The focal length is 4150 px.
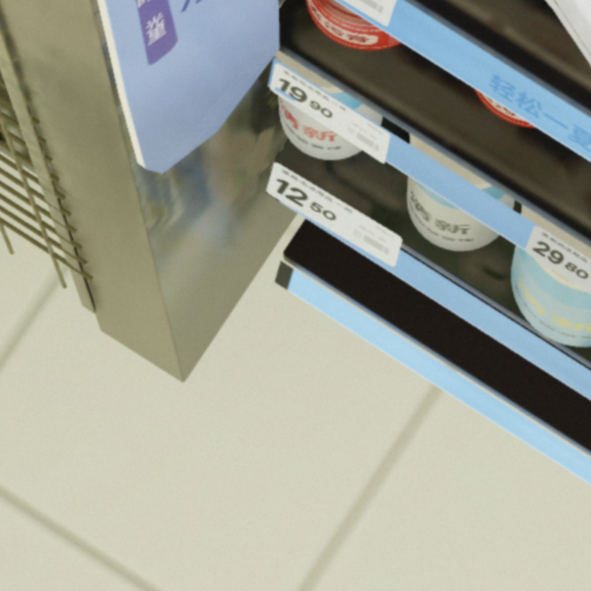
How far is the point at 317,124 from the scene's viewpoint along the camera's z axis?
2684mm

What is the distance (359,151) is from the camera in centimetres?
278.0

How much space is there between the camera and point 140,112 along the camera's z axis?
2113mm

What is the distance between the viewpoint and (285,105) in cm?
269.7

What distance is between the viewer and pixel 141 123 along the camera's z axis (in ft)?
6.990

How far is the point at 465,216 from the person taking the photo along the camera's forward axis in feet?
8.726

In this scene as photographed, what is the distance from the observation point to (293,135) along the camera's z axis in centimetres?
275.8

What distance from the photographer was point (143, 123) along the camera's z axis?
6.998ft
